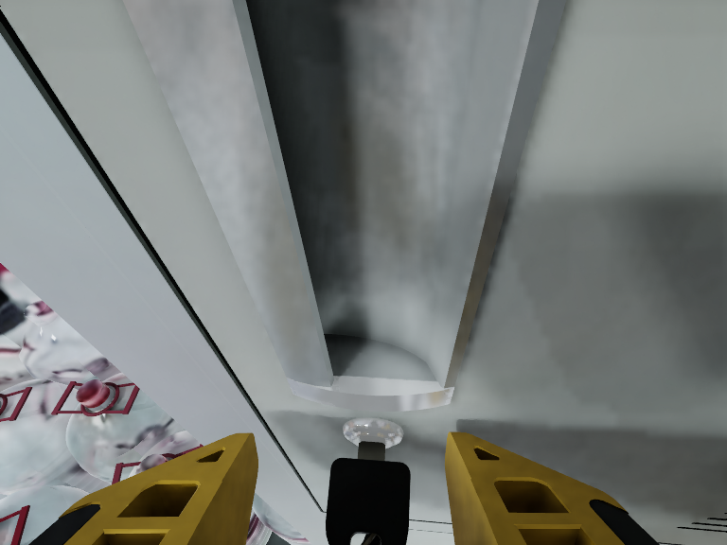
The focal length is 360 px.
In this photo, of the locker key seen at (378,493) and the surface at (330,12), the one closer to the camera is the surface at (330,12).
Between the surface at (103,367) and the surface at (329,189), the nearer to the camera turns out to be the surface at (329,189).
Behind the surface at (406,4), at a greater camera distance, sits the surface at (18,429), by 0.78 m.
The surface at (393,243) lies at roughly 0.07 m from the camera.
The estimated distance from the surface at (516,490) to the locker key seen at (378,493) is 0.04 m.
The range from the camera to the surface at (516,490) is 0.07 m.
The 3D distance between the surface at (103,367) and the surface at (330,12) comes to 1.28 m.
